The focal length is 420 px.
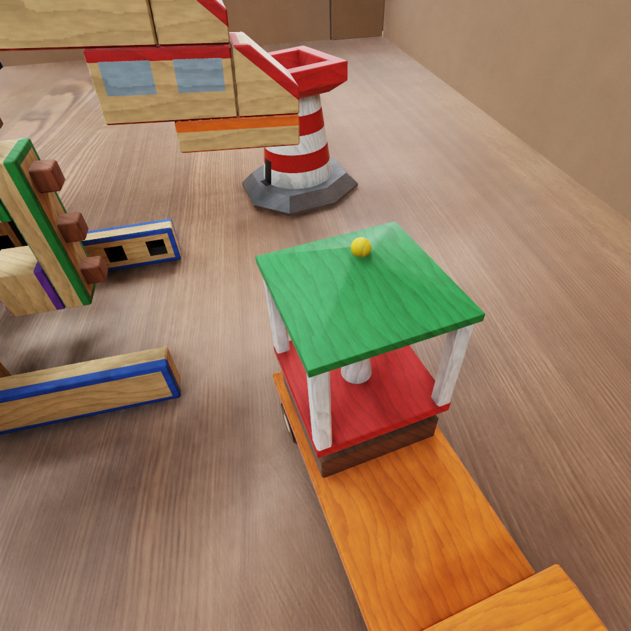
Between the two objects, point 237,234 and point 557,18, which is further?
point 557,18

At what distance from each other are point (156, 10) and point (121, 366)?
171mm

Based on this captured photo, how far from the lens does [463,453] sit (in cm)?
22.2

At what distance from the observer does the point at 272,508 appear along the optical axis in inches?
8.13

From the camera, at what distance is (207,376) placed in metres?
0.27

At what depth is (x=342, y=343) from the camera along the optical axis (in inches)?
5.07

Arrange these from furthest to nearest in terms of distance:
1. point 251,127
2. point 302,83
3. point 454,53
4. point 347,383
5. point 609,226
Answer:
point 454,53 > point 609,226 > point 302,83 > point 251,127 > point 347,383

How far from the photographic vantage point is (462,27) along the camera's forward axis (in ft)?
1.94

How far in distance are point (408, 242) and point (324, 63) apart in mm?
257

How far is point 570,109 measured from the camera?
417mm

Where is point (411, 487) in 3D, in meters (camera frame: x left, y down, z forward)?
(-0.040, 0.073, 0.178)

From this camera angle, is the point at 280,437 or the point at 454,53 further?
the point at 454,53

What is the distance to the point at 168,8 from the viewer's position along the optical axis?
0.588ft

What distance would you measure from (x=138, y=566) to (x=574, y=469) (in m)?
0.22

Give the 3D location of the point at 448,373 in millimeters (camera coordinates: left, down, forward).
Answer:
(-50, 22, 159)

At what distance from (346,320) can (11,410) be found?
207 millimetres

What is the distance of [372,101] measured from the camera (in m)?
0.62
